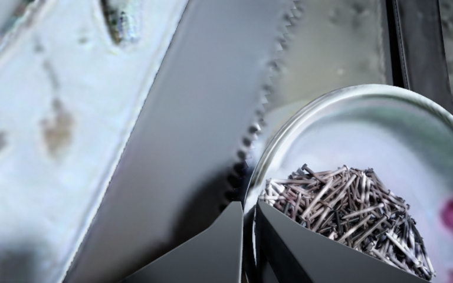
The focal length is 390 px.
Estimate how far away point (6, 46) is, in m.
0.163
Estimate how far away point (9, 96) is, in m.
0.161
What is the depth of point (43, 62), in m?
0.167
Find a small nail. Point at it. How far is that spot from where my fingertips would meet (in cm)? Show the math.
Where the fingertips would meet: pixel (247, 220), depth ≈ 11.8 cm
Small nail: pixel (324, 189), depth ≈ 14.1 cm
Ahead = object depth - fingertip depth = 14.1 - 11.8 = 2.3 cm
Right of the fingertips ≈ 2.9 cm
Down from the fingertips ≈ -0.7 cm
Straight-line distance = sqrt(ahead^2 + right^2 + down^2) = sqrt(2.3^2 + 2.9^2 + (-0.7)^2) = 3.8 cm
